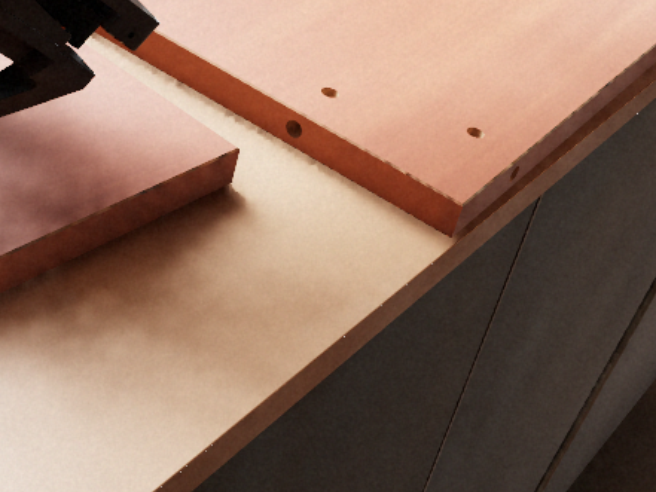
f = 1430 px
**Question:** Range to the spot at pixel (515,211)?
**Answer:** approximately 62.9 centimeters

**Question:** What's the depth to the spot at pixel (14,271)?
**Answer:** approximately 48.7 centimeters

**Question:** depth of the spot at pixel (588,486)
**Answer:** approximately 165.0 centimeters

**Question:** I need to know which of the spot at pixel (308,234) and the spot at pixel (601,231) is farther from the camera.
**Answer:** the spot at pixel (601,231)

